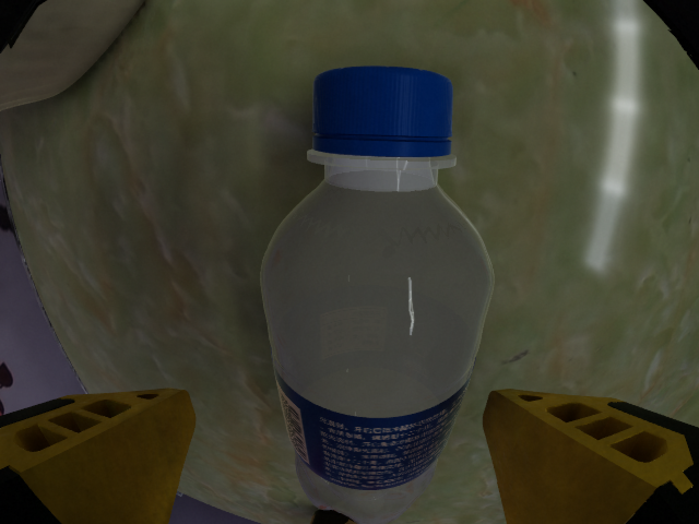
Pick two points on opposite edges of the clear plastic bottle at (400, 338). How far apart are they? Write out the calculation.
Physical size ≈ 4.7 cm
Endpoints: (268, 334), (480, 341)
Size in pixels = √((480 − 268)² + (341 − 334)²) = 212 px
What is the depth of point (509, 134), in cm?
8.7
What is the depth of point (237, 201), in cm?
11.5
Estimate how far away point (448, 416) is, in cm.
7.5
